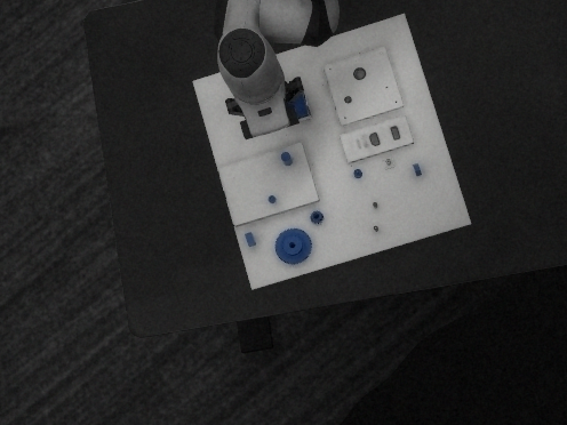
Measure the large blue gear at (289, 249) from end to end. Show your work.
Physical size ≈ 6.2 cm
Edge pixels: (280, 259), (306, 233)
Size in pixels = √((306 − 280)² + (259 − 233)²) = 37 px
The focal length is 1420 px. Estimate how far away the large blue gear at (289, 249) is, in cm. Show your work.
Distance = focal length × physical size ÷ size in pixels = 1420 × 6.2 ÷ 37 = 237.9 cm
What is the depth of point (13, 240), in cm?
327.6
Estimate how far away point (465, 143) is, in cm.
238.6
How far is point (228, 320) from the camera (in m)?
2.41
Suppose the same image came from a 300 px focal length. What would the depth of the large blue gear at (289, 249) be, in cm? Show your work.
Distance = focal length × physical size ÷ size in pixels = 300 × 6.2 ÷ 37 = 50.3 cm
